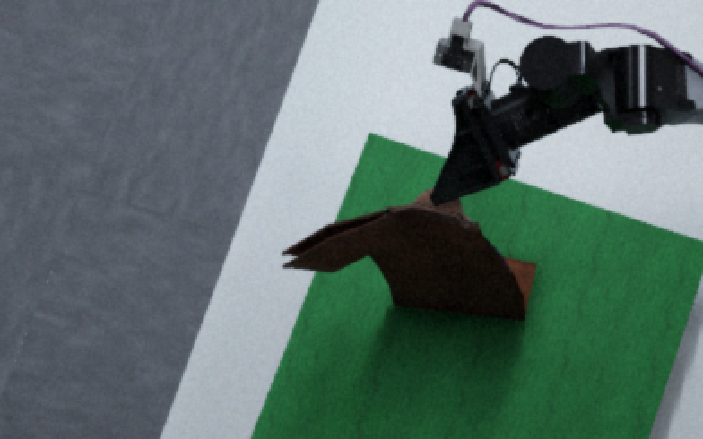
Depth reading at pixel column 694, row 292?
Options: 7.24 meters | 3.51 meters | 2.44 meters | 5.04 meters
2.44 meters
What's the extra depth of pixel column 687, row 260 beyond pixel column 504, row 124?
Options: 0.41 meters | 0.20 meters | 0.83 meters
0.41 meters
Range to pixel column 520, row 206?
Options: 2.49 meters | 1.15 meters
2.49 meters
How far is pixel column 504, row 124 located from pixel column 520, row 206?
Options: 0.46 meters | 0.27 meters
0.46 meters
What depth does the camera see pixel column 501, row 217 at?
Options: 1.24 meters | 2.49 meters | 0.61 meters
2.49 meters
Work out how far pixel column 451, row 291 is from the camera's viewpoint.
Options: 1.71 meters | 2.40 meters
2.40 meters
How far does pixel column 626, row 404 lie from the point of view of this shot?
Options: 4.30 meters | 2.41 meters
2.41 meters
